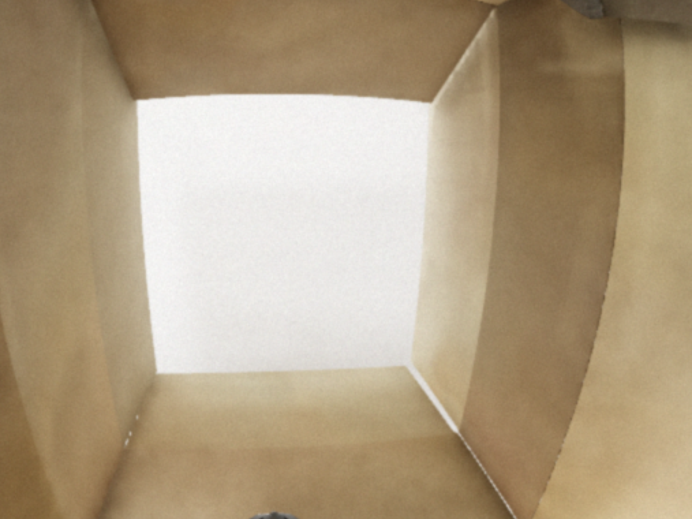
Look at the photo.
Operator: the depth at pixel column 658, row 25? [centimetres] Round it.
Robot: Roughly 11 cm.
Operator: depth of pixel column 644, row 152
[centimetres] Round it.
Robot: Roughly 12 cm.
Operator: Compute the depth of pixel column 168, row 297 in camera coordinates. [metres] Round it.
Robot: Roughly 0.36 m.
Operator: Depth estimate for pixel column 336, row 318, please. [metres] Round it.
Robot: Roughly 0.40 m.
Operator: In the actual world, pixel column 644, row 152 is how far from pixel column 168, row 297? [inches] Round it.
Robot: Roughly 14 in.
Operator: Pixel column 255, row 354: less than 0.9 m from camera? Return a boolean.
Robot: True
